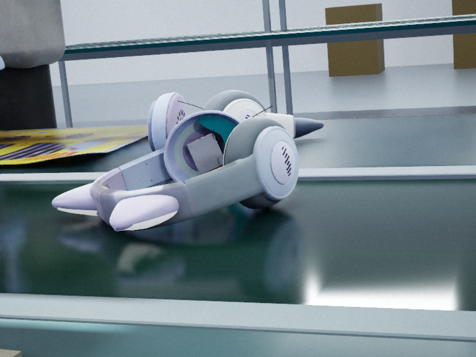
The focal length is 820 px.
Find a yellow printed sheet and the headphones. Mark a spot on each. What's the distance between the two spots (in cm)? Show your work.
Yellow printed sheet: pixel (103, 137), depth ~ 133.0 cm
Headphones: pixel (249, 164), depth ~ 75.4 cm
Gap in the image plane ~ 23.5 cm
Depth gap = 133.0 - 75.4 = 57.6 cm
Total distance = sqrt(gap in the image plane**2 + depth gap**2) = sqrt(23.5**2 + 57.6**2) = 62.2 cm
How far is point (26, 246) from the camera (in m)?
0.737
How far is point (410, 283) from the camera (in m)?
0.561
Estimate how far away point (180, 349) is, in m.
0.473
